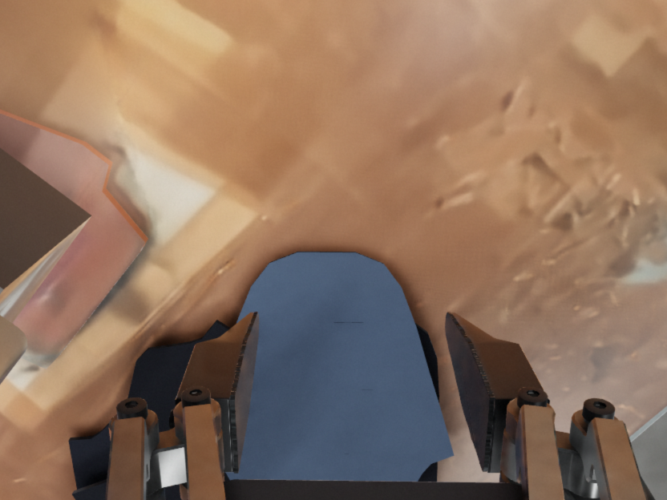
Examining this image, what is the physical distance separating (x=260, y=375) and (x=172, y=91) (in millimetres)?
123

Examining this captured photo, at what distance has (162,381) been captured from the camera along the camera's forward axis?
314mm

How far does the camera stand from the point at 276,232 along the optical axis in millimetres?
299

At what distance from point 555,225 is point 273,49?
5.29 inches

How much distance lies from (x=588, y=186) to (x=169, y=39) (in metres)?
0.176

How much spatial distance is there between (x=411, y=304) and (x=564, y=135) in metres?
0.093

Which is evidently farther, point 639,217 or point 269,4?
point 639,217

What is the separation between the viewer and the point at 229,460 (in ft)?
0.539

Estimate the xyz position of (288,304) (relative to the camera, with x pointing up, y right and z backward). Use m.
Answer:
(-0.023, -0.019, -0.300)

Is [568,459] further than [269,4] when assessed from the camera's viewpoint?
No

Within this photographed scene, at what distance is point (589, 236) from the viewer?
0.296 m

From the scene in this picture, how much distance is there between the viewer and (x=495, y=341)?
0.608ft

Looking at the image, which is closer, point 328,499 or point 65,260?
point 328,499

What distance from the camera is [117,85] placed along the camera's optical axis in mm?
280

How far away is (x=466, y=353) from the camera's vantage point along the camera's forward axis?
0.611ft

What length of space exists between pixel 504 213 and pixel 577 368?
3.17 inches

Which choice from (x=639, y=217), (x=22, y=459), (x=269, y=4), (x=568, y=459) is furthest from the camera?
(x=22, y=459)

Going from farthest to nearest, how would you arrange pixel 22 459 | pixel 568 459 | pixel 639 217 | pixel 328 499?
pixel 22 459 → pixel 639 217 → pixel 568 459 → pixel 328 499

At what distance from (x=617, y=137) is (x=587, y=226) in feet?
0.123

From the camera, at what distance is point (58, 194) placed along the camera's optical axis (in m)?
0.240

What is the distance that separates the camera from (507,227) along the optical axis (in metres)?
0.296

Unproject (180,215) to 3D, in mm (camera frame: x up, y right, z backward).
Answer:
(14, -64, -297)

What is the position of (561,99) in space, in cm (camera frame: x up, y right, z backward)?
(5.8, 8.8, -27.8)
